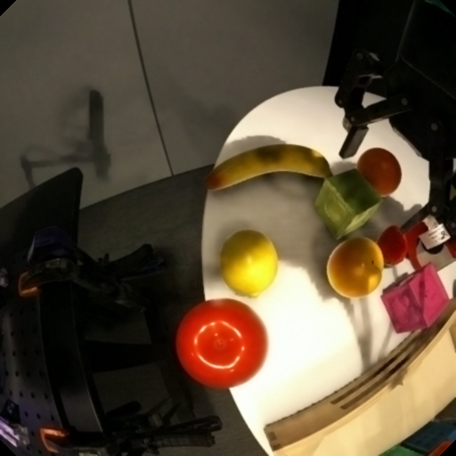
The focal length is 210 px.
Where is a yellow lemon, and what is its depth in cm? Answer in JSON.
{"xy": [240, 260], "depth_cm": 17.1}
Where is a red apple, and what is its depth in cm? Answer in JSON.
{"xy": [240, 346], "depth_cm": 12.1}
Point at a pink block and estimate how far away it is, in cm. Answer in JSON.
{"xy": [416, 295], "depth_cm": 14.4}
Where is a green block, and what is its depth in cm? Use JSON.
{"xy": [349, 212], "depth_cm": 20.1}
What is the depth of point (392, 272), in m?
0.211
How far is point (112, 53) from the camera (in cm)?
56.1
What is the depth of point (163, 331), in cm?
74.3
